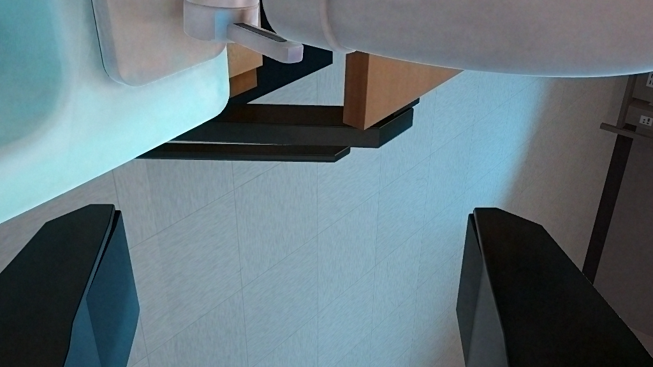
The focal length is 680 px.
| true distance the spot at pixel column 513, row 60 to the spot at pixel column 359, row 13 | 2.2 centimetres |
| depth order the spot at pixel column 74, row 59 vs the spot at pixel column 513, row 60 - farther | the spot at pixel column 74, row 59 |
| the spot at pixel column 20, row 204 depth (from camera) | 22.8 centimetres |
